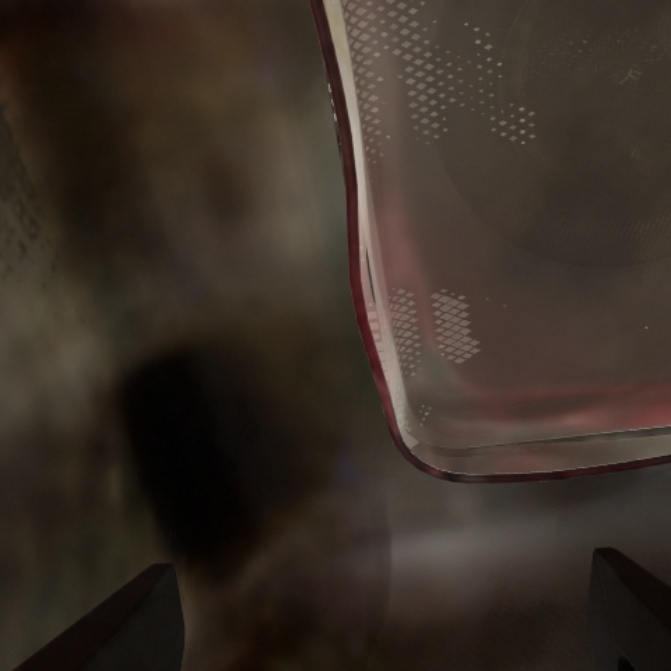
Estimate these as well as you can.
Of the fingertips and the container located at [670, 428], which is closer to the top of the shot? The container located at [670, 428] is nearer the top of the shot than the fingertips.
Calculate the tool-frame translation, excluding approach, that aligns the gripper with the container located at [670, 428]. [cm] It's 9.9 centimetres to the right and 6.1 centimetres down in the gripper's frame.
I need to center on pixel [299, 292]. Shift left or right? Left, as far as I can tell.
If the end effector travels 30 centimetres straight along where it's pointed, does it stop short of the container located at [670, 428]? No
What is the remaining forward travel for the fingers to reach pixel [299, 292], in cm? Estimated 16.1 centimetres.
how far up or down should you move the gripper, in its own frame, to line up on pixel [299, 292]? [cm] The TCP, moving up or down in gripper coordinates to center on pixel [299, 292], needs to go 1.6 centimetres down.
